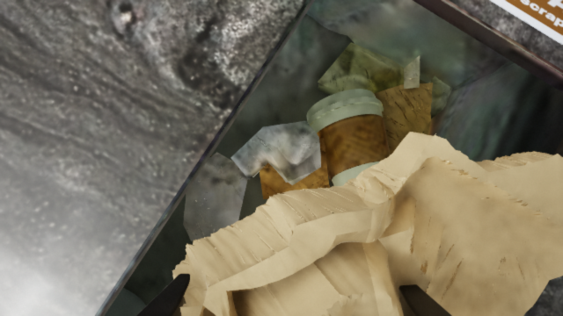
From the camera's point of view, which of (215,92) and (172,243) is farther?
(172,243)

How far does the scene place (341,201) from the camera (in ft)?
0.313

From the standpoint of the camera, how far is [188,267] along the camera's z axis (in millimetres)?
109

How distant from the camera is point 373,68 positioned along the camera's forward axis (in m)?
0.435

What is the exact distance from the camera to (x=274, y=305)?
0.290 feet

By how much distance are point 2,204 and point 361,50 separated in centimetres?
37.9

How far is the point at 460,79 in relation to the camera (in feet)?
1.390

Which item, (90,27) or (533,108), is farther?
(533,108)

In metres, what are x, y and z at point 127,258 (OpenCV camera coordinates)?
(-0.068, 0.045, 0.155)

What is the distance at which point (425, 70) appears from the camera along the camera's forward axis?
1.464 ft

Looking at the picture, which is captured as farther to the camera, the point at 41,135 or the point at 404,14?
the point at 404,14

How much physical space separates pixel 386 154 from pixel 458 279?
10.80 inches

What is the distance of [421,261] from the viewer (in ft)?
0.327

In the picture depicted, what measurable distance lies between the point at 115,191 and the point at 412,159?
128 millimetres

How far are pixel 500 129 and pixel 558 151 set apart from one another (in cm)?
13.8

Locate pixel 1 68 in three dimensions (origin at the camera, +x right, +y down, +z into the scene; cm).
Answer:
(-12.9, -4.1, 16.1)

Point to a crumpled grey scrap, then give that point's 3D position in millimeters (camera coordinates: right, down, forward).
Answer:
(273, 145), at (-8, -13, 350)

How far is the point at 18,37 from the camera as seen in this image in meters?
0.163
